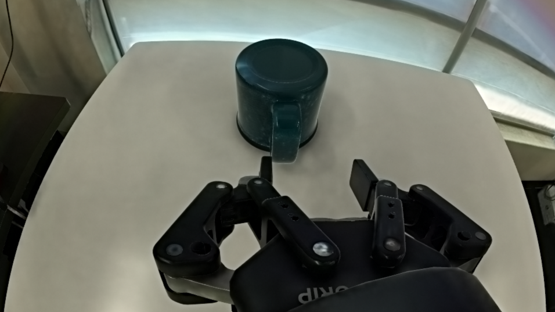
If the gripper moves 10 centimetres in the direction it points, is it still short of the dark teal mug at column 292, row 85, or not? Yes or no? No.
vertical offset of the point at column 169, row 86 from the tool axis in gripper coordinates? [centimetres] 4.5 up
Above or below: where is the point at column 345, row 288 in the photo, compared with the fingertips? Below.
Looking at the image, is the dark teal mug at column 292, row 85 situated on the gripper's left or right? left
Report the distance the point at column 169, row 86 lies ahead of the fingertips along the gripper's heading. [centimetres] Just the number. 18.9
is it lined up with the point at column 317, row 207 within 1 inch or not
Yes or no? No.
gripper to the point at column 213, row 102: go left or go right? left
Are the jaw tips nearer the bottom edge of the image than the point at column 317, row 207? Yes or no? No.
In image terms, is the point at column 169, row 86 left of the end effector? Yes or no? Yes.
